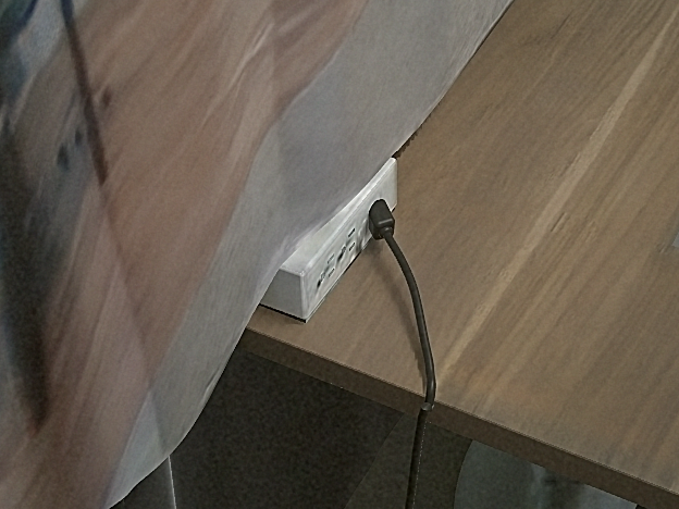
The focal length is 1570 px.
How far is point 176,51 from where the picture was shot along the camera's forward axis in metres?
0.813

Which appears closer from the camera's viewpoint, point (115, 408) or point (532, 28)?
point (115, 408)

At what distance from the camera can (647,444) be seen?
100.7cm

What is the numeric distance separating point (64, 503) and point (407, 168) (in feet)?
1.559

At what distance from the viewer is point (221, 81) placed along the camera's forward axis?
0.877 metres

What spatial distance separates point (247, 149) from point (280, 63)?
5.6 centimetres

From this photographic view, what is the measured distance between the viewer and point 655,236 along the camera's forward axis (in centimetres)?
115.1

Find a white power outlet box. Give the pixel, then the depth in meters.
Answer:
(292, 289), 1.068 meters

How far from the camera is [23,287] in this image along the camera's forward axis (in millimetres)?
724

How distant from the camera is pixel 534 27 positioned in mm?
1348

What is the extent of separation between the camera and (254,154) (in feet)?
3.170

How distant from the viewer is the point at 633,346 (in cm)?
107.0

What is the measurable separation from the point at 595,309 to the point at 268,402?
1.119 feet

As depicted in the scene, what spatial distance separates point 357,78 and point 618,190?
0.255 metres

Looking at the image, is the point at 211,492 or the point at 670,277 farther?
the point at 211,492

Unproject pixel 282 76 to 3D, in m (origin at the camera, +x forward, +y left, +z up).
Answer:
(0.961, 0.035, 0.109)

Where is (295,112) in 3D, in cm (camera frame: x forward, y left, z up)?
(99.1, 2.8, 9.0)

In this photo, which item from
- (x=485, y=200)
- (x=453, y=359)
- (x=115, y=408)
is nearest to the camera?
(x=115, y=408)
